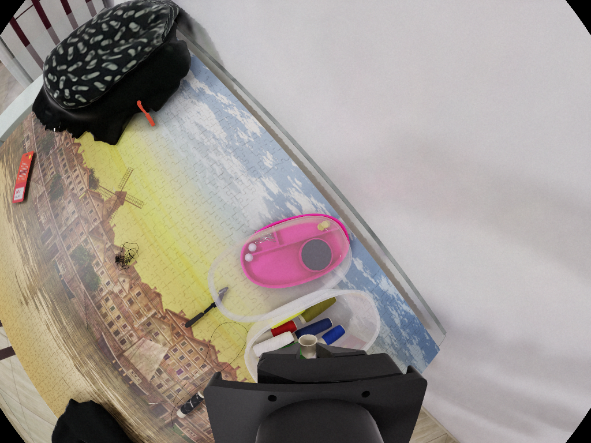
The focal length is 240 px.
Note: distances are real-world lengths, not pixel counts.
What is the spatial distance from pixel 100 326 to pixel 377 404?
33.1 cm

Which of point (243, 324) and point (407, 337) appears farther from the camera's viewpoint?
point (407, 337)

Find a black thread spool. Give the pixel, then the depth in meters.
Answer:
(186, 408), 0.214 meters

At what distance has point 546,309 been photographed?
0.13 meters

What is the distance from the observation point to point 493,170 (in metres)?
0.13

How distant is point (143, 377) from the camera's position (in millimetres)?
222

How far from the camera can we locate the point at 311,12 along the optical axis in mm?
157

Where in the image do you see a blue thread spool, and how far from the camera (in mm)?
[337, 333], 271 mm

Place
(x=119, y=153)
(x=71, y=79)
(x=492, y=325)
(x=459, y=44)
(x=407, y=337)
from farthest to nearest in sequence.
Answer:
(x=407, y=337)
(x=119, y=153)
(x=492, y=325)
(x=71, y=79)
(x=459, y=44)

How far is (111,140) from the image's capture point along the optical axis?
0.27 m

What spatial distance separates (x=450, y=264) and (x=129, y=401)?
0.45 metres

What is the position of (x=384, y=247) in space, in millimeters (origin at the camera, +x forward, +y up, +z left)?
(330, -38, -128)

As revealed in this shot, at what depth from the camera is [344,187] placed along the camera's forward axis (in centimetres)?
31.8

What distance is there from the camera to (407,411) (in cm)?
8.1

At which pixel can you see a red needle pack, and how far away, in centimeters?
(25, 179), 21.7 centimeters

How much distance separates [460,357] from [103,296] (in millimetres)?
599

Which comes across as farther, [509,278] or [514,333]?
[514,333]

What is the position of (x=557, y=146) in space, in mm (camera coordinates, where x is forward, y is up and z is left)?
(79, 46, -161)

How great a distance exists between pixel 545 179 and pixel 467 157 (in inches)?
2.56

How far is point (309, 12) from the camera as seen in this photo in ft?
0.52

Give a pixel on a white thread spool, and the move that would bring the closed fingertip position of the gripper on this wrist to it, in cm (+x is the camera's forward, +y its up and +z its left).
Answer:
(268, 345), offset (6.0, -3.0, 4.1)
